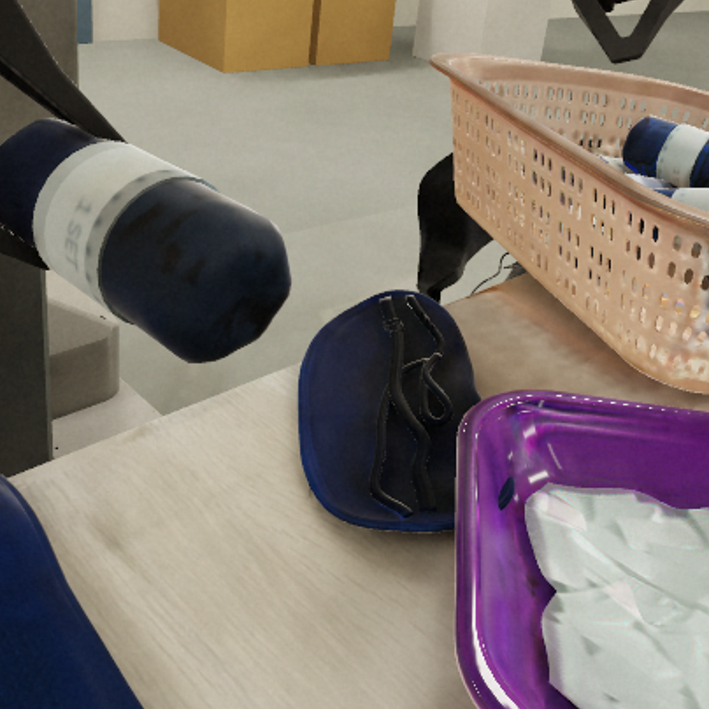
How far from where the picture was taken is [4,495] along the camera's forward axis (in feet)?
1.176

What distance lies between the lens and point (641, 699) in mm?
318

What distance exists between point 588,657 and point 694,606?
0.059 m

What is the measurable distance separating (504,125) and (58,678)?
412 mm

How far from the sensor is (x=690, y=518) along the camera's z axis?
387mm

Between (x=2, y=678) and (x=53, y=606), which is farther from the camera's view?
(x=53, y=606)

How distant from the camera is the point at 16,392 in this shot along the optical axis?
98.4 centimetres

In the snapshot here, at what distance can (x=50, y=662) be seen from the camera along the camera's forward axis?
0.983ft

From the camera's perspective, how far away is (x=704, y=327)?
0.455m

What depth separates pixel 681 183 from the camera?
688mm

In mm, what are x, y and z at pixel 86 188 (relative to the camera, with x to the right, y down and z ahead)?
(-67, -42, 226)

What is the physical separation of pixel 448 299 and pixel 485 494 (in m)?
1.835

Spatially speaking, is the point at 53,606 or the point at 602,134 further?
the point at 602,134

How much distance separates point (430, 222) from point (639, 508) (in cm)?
83.6

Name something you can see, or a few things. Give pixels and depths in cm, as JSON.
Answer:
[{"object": "pink plastic basket", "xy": [688, 325], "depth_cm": 45.8}, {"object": "blue eye mask", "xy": [409, 367], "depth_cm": 46.4}, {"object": "banded roll", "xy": [183, 274], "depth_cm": 20.1}]

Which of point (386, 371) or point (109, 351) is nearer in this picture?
point (386, 371)

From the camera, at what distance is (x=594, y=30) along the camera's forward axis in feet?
1.434

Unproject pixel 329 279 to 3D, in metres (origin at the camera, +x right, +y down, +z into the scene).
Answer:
(-0.061, -0.184, 2.197)
